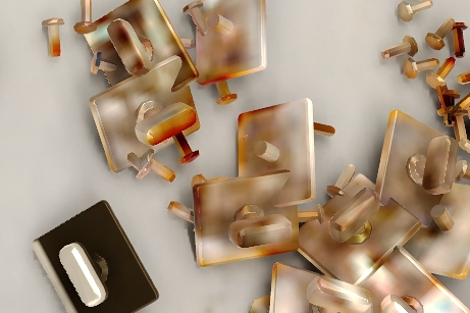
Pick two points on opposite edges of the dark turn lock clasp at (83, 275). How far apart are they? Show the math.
Actual span ≈ 2.0 cm
Edge pixels: (56, 291), (134, 247)
Span in pixels = sqrt((134 - 56)^2 + (291 - 247)^2) = 90 px
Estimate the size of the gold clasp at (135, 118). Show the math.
Actual span ≈ 2.5 cm
Edge pixels: (100, 137), (190, 91)
Span in pixels = sqrt((190 - 100)^2 + (137 - 91)^2) = 101 px
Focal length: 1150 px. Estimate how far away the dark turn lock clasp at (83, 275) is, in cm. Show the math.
Depth = focal length * actual span / span in pixels = 1150 * 2.0 / 90 = 25.6 cm
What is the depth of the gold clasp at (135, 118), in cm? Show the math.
Depth = focal length * actual span / span in pixels = 1150 * 2.5 / 101 = 28.5 cm
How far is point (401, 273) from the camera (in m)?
0.265
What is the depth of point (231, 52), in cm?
27.5
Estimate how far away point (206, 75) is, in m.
0.278
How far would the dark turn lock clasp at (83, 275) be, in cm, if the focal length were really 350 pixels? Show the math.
Depth = focal length * actual span / span in pixels = 350 * 2.0 / 90 = 7.8 cm
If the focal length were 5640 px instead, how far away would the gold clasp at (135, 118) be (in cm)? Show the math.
Depth = focal length * actual span / span in pixels = 5640 * 2.5 / 101 = 139.6 cm
